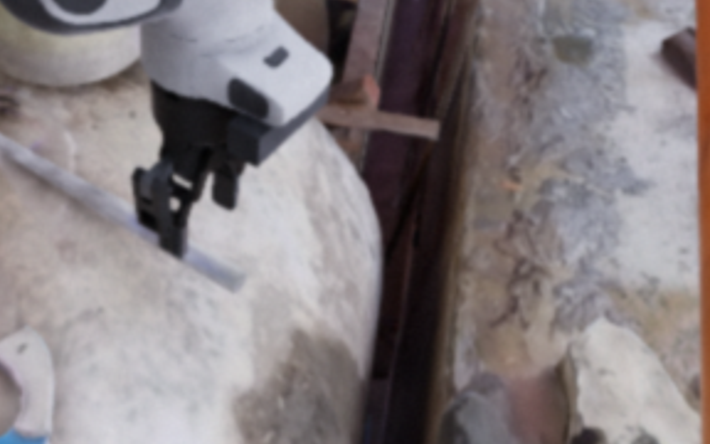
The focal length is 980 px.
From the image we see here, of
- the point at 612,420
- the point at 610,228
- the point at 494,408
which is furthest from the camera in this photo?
the point at 610,228

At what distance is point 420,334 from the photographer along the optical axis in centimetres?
139.1

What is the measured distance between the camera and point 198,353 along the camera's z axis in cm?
85.4

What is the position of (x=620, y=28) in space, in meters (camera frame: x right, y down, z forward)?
(0.388, -0.283, 1.459)

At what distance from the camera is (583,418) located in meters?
0.887

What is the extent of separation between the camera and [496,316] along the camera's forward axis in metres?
1.064

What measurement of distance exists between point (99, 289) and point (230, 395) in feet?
0.478

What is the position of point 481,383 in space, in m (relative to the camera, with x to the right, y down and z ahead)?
(0.128, 0.163, 0.992)

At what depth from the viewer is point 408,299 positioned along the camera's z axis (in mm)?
1594

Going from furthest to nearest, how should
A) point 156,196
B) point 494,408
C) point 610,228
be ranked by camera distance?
point 610,228 → point 494,408 → point 156,196

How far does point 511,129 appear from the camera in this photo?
1287 millimetres

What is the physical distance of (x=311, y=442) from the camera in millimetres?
890

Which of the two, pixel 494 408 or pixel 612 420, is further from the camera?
pixel 494 408

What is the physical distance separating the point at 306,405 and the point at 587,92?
65.8 cm

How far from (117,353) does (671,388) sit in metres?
0.512

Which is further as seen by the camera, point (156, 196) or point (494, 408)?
point (494, 408)

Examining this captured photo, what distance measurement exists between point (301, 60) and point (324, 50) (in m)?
1.431

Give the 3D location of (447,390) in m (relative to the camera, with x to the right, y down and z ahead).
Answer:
(0.094, 0.171, 0.994)

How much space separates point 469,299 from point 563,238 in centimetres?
15.2

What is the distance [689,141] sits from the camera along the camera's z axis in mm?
1284

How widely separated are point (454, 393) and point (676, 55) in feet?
2.151

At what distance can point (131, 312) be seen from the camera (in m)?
0.837
